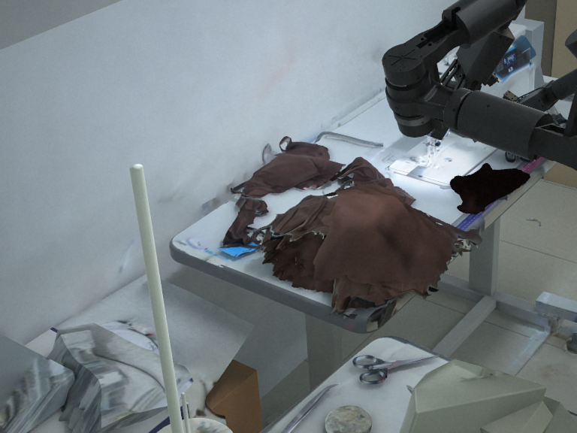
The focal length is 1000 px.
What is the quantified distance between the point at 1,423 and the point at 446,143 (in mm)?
1270

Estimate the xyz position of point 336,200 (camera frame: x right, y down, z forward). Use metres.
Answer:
(0.097, -0.032, 2.003)

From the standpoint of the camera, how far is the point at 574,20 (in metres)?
3.469

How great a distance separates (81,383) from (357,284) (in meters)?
0.550

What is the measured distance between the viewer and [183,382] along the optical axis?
1841 mm

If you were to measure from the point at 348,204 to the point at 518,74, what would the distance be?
0.761 metres

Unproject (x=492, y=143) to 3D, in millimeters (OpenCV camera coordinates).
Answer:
(304, -109, 1493)

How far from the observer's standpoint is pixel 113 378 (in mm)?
1800

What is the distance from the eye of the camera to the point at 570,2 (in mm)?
3448

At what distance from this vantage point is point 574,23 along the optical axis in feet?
11.396

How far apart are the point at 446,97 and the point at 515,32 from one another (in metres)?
1.017

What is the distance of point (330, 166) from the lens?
2.340 m

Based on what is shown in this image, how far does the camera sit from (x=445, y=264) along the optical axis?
2.027 meters

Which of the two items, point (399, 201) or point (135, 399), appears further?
point (399, 201)

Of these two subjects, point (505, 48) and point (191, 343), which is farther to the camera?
point (191, 343)

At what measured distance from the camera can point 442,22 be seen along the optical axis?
5.168ft

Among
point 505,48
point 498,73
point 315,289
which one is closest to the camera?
point 505,48
